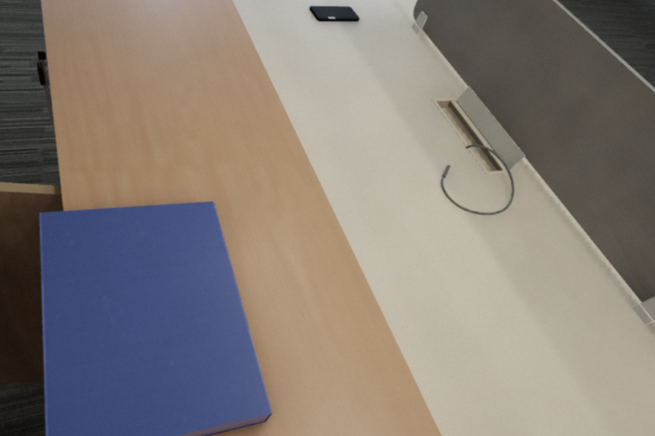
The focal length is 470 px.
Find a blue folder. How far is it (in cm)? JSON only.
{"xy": [181, 366], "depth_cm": 54.6}
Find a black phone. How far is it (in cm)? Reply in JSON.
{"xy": [336, 16], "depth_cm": 146.6}
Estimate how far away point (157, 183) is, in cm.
74.4
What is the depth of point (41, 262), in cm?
58.0
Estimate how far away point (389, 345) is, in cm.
66.5
